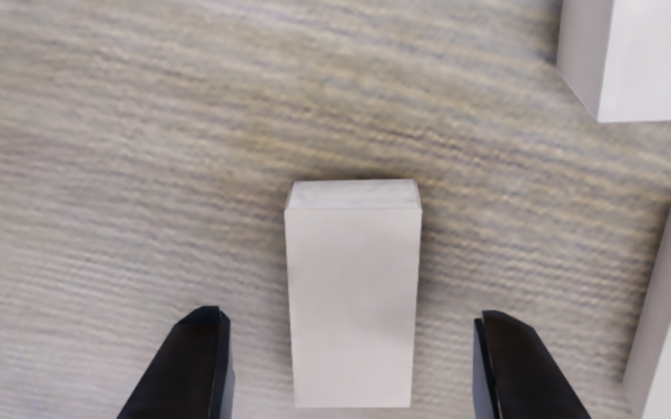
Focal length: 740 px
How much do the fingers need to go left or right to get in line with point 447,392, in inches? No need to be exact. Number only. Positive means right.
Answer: +1
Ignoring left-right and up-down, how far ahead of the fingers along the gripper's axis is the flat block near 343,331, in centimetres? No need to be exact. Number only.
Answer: 1
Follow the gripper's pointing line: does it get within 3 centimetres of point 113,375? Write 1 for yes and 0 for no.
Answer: 0
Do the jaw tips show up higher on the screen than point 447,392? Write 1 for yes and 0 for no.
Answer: 1
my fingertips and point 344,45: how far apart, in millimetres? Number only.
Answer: 67
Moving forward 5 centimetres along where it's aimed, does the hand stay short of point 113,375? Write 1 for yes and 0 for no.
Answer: 0
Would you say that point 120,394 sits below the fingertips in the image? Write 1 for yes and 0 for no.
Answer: 1
